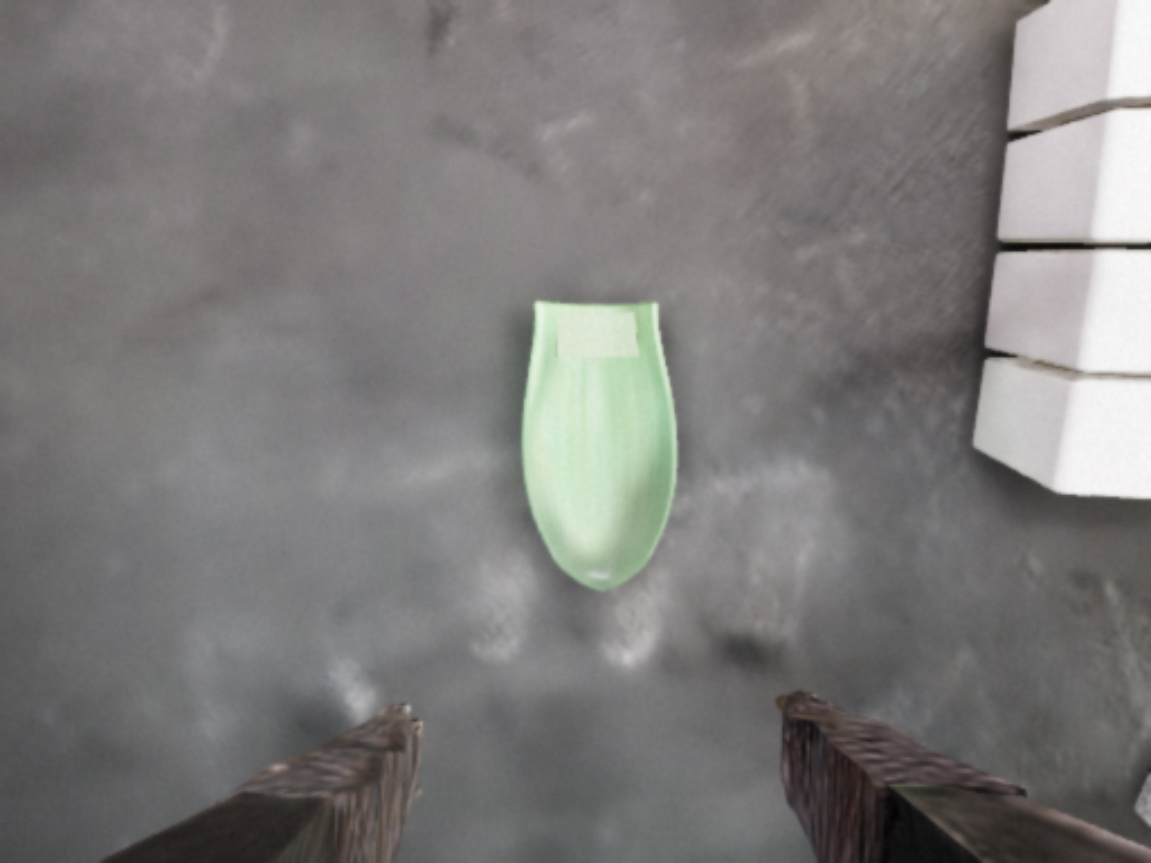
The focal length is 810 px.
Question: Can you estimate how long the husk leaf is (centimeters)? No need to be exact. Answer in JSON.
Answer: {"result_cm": 6}

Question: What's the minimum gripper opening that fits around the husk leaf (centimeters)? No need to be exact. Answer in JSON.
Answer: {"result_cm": 3}

